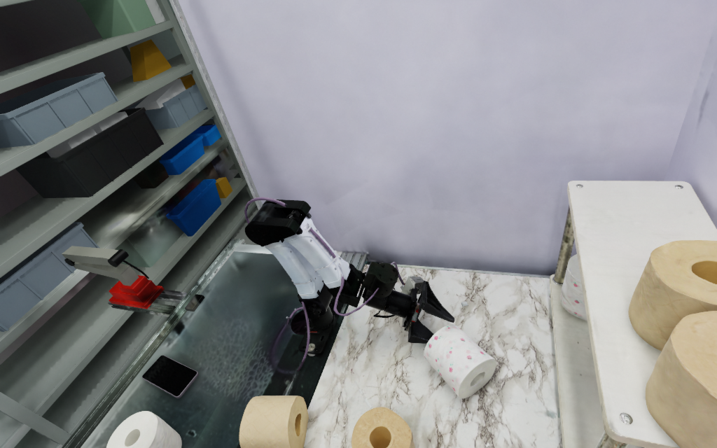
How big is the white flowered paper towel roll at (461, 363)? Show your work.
Real span ≈ 15.2 cm
Edge pixels: (433, 335), (484, 385)
Apparent span = √((484 − 433)² + (385 − 335)²) = 71 px
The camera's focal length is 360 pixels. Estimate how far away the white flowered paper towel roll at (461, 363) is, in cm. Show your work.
Depth = focal length × real span ÷ apparent span = 360 × 15.2 ÷ 71 = 77.1 cm
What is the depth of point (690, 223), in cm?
59.6
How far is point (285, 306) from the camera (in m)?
1.112
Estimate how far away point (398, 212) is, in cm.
107.7
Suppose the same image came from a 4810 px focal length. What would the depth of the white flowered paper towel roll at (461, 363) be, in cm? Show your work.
Depth = focal length × real span ÷ apparent span = 4810 × 15.2 ÷ 71 = 1029.7 cm
